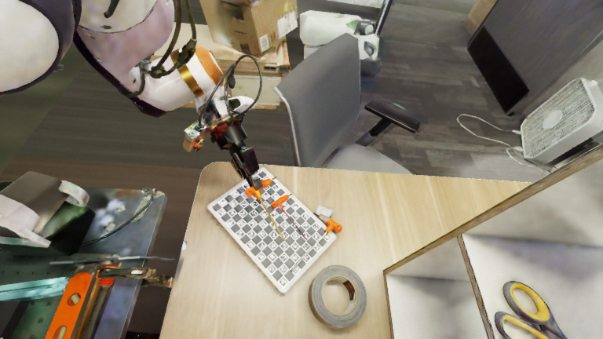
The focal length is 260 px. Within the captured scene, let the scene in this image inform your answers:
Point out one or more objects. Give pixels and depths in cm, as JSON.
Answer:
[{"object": "grey duct tape roll", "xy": [315, 286], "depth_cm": 57.7}, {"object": "orange spirit level", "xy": [67, 322], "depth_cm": 41.9}, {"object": "orange handled hex key", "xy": [337, 227], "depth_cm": 67.4}]

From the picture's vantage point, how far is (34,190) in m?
0.391

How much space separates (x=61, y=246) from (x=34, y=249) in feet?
0.158

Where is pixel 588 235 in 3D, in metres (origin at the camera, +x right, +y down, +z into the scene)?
(0.429, 0.098, 0.383)

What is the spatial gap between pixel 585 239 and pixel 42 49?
2.220 ft

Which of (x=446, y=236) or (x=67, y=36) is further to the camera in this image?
(x=446, y=236)

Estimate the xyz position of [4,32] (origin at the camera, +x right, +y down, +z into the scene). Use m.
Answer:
(-0.163, -0.075, 0.141)

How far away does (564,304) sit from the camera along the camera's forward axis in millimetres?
361

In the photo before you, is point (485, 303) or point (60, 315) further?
point (60, 315)

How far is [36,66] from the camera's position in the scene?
16.8cm

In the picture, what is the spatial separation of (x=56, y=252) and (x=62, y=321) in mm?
130

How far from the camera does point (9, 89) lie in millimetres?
170

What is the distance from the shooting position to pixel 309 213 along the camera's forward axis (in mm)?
714

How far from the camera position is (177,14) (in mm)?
298

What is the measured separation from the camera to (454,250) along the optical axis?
1.545 feet

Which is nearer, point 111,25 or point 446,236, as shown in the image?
point 111,25

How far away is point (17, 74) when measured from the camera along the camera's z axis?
0.161m

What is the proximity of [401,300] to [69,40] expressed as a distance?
721 mm
